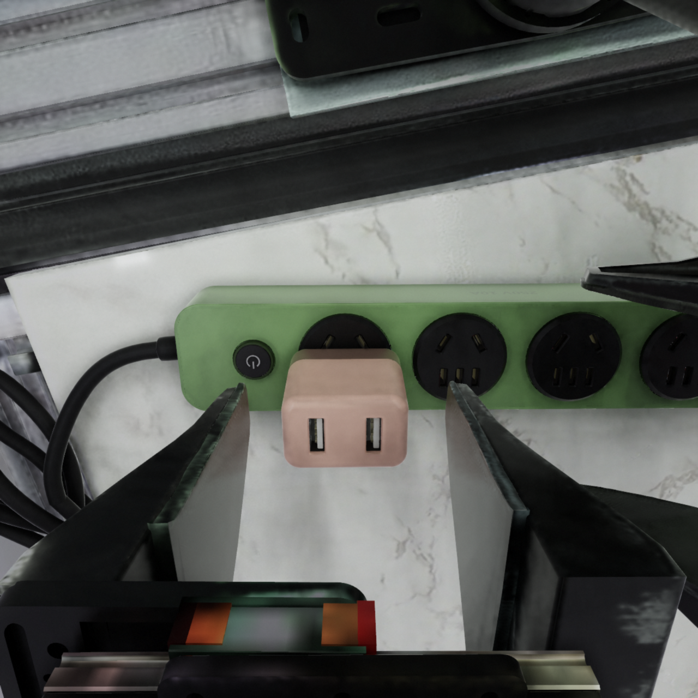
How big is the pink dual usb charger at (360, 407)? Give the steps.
Actual size ≈ 3.9 cm
Edge pixels: (281, 408), (408, 407)
Apparent size = sqrt((408 - 281)^2 + (408 - 407)^2) = 127 px
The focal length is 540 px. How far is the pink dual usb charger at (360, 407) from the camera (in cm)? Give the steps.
Depth = focal length * actual size / apparent size = 540 * 3.9 / 127 = 16.6 cm
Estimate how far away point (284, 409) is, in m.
0.17
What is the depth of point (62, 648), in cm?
8.8
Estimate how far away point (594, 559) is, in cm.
9.2
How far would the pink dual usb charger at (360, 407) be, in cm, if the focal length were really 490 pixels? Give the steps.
Depth = focal length * actual size / apparent size = 490 * 3.9 / 127 = 15.0 cm
